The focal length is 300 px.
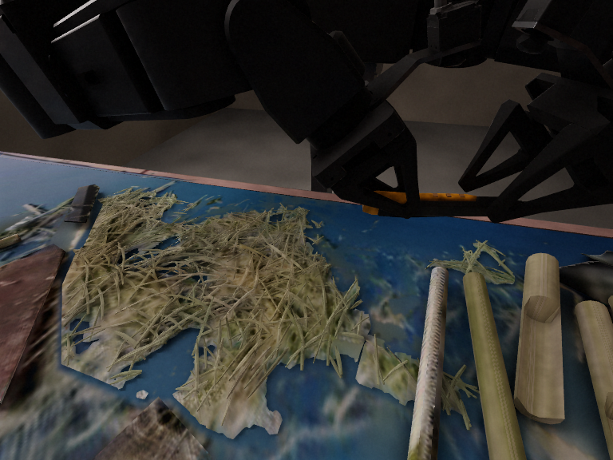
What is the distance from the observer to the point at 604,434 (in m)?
0.217

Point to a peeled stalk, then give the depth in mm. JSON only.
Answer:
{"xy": [538, 285], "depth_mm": 301}

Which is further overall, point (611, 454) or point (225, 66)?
point (611, 454)

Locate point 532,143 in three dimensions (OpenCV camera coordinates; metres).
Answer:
(0.199, -0.076, 0.265)

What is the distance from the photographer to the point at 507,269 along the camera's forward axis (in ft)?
1.164

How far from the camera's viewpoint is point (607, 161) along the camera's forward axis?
7.63 inches

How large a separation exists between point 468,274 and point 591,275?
0.477 ft

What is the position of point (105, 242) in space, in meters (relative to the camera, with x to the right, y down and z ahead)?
(-0.264, 0.016, 0.395)

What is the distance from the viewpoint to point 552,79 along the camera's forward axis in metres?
0.235

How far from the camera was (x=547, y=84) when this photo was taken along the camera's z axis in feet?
0.792

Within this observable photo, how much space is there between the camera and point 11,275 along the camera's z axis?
34.2 centimetres

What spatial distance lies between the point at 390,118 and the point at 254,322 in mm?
220

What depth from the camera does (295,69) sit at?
174 millimetres

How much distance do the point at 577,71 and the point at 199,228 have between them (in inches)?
16.26

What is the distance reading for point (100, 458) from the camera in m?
0.209

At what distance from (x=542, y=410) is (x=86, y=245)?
1.661ft

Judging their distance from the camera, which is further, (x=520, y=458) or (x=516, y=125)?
(x=516, y=125)

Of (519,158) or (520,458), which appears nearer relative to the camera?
(520,458)
